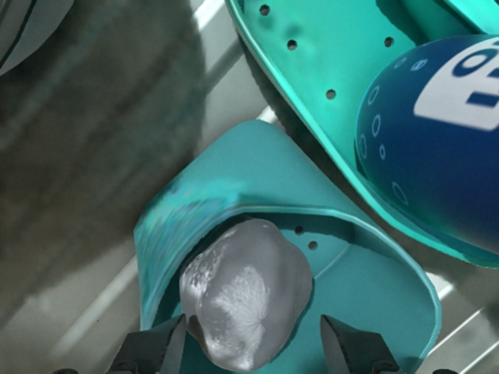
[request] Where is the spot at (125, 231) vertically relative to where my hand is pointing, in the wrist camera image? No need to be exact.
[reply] Go 2 cm up.
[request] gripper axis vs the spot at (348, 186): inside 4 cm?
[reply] No.
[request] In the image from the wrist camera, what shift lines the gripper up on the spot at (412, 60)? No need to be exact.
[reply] Go 6 cm to the right and 9 cm up.
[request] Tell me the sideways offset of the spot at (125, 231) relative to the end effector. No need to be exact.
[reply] 5 cm to the left, more or less.
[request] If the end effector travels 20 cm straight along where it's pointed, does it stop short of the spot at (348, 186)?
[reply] No.
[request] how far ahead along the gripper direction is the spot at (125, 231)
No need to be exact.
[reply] About 5 cm, forward only.
